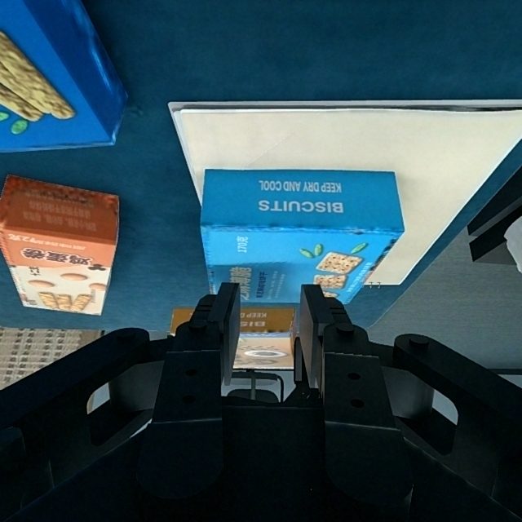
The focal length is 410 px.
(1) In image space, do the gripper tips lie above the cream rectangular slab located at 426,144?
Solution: no
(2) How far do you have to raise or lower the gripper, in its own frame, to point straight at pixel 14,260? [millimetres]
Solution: down by 40
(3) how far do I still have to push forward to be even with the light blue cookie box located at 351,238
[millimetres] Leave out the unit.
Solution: 136
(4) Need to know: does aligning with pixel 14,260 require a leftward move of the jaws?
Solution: yes
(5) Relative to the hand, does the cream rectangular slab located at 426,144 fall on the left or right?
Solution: right
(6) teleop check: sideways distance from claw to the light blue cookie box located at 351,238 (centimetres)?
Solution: right by 5.6
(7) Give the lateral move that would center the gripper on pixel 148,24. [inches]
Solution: left by 2.3
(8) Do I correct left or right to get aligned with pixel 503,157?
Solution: right
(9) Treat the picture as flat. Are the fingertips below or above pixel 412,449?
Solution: above
